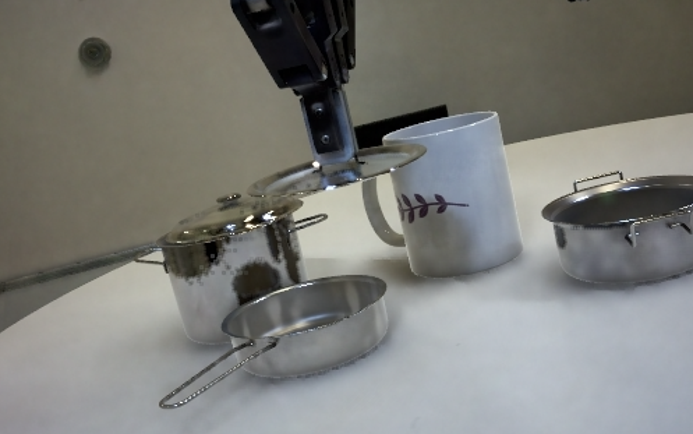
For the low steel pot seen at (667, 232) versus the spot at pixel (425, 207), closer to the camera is the low steel pot seen at (667, 232).
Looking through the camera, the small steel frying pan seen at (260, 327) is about 51.9 centimetres away.
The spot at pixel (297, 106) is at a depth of 170.4 centimetres.
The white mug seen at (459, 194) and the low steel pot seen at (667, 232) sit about 13.7 centimetres from each other.
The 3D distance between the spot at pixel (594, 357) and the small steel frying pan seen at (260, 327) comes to 21.3 centimetres.
